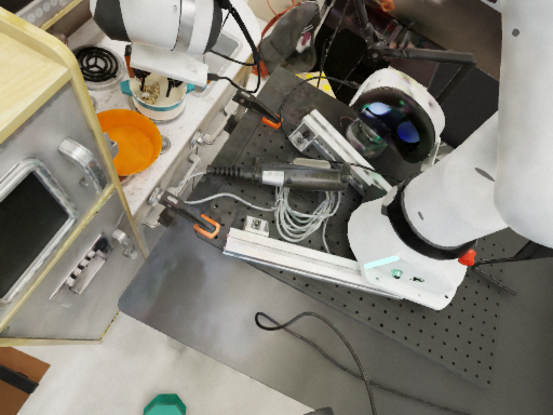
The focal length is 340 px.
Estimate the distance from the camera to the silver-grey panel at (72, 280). Approx. 0.570 m.
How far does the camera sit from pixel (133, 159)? Approx. 0.742 m.
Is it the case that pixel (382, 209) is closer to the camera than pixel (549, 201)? No.
